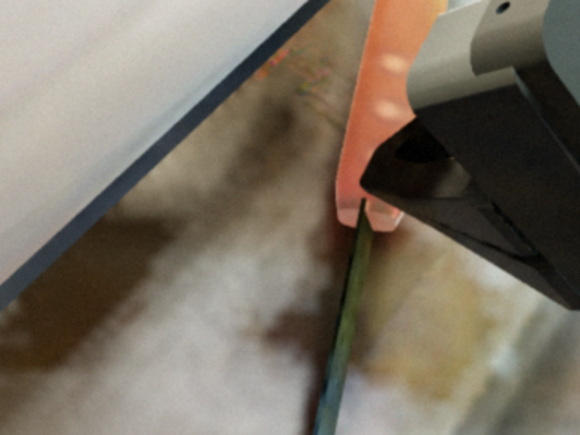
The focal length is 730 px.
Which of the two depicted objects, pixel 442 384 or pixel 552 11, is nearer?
pixel 552 11

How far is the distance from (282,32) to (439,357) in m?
0.152

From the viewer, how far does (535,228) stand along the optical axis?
13.1 cm

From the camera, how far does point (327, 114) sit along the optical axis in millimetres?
270

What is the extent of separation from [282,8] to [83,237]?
16.9cm

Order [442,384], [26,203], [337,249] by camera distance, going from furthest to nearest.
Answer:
1. [337,249]
2. [442,384]
3. [26,203]

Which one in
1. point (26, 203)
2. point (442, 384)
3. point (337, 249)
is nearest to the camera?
point (26, 203)

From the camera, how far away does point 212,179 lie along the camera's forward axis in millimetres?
260

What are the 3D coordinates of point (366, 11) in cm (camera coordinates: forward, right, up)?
(29.2, 3.1, 8.3)

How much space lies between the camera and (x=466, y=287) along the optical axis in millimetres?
235

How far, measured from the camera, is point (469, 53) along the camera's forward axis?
107 millimetres

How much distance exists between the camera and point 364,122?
0.250 metres

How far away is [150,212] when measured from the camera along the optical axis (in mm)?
255

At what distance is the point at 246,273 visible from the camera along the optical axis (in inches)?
9.55

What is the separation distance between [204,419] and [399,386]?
59 mm

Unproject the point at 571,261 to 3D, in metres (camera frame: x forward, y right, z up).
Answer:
(0.135, 0.054, -0.009)

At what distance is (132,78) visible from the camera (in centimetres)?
10.5

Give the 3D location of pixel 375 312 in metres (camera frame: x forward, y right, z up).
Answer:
(0.233, 0.028, -0.031)

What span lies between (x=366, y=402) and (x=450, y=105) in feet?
0.431

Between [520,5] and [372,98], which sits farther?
[372,98]

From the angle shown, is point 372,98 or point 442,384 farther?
point 372,98

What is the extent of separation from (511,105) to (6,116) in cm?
7.4

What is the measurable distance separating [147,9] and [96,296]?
0.140 m
